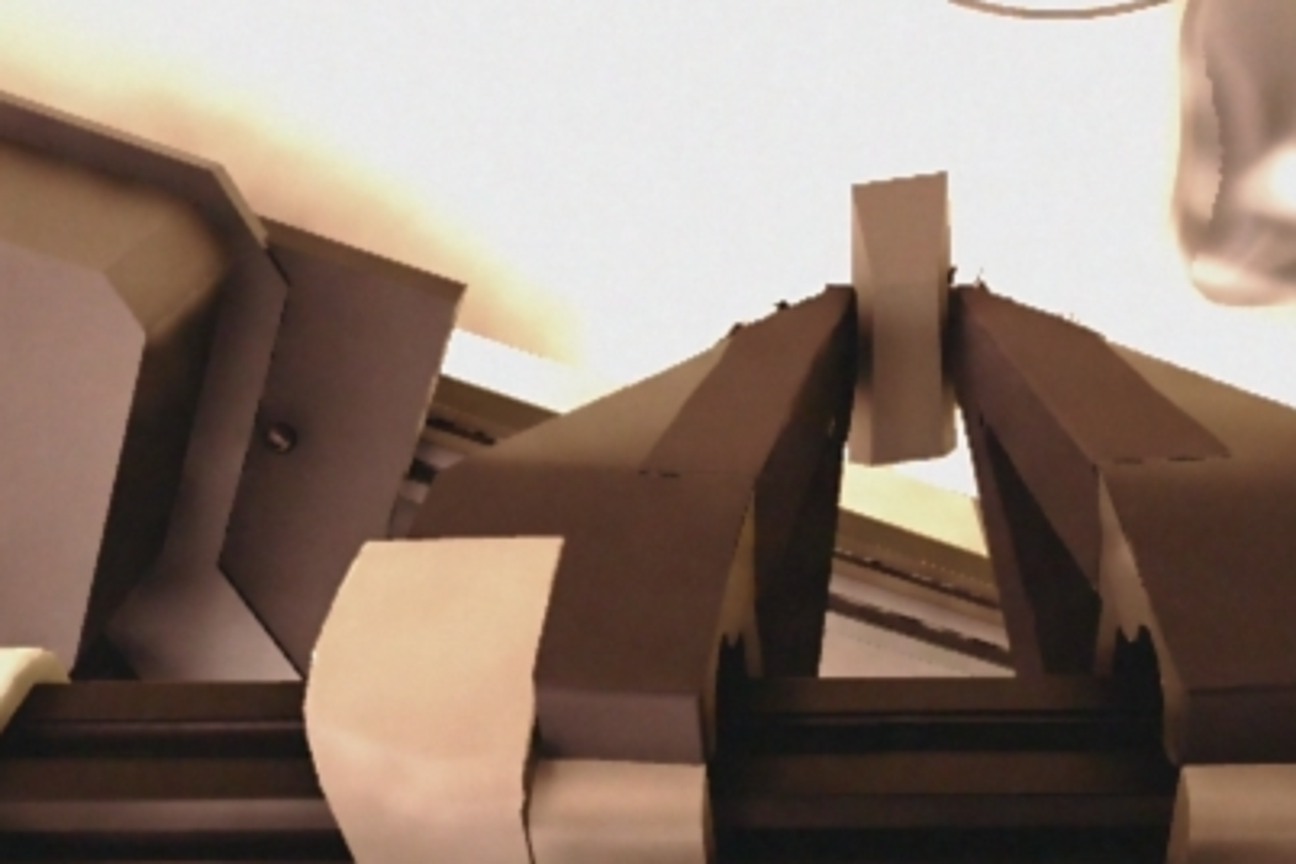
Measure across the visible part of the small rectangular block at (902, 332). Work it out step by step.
Real span ~ 3.7 cm
Endpoints: (902, 178), (902, 463)
Apparent span = 463 - 178 = 285 px
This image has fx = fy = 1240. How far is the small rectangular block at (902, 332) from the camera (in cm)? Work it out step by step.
Depth = focal length * real span / apparent span = 1240 * 3.7 / 285 = 16.1 cm
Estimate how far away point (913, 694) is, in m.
0.086
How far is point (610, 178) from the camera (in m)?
0.343
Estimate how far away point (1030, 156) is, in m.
0.345
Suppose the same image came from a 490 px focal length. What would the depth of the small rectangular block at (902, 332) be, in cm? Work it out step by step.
Depth = focal length * real span / apparent span = 490 * 3.7 / 285 = 6.4 cm
